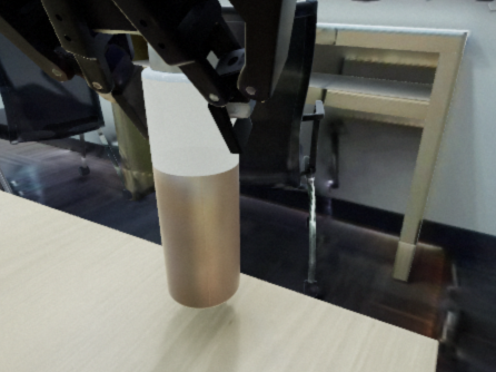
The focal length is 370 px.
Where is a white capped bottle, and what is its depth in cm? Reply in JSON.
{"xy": [208, 240], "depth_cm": 20.7}
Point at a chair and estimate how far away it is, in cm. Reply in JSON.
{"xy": [37, 110], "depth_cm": 150.3}
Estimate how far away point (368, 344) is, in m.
0.239
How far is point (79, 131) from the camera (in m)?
1.658
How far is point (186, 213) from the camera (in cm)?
19.7
